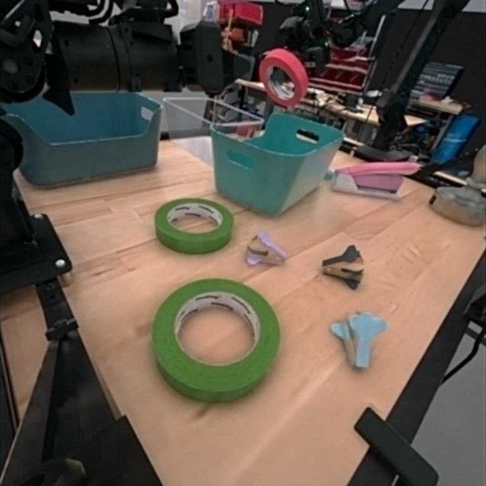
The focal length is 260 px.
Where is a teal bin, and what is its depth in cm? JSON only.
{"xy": [274, 158], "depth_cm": 39.1}
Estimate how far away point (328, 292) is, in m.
0.346
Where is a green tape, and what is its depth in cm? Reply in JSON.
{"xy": [205, 206], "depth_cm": 43.0}
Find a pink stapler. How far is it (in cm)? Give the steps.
Position in the image: (362, 175)
Edge pixels: (331, 181), (403, 181)
Size in pixels = 403 − 331 = 72 px
Physical size ≈ 15.7 cm
Depth = focal length × physical size / size in pixels = 260 × 15.7 / 72 = 56.7 cm
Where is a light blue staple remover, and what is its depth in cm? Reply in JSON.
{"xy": [362, 323], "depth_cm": 25.7}
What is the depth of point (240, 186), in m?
0.464
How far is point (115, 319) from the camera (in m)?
0.271
